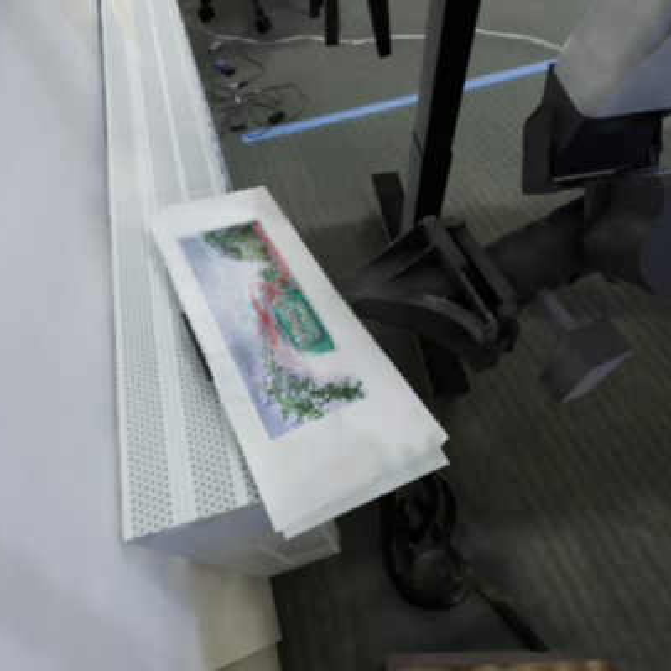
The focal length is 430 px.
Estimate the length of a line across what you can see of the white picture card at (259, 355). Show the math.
True span ≈ 12.6 cm
Opposite edges: (208, 379), (353, 314)
Span in the image = sqrt((353 - 208)^2 + (379 - 314)^2) = 159 px
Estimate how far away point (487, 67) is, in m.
1.537
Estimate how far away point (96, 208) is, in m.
0.407
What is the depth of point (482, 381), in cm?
89.1
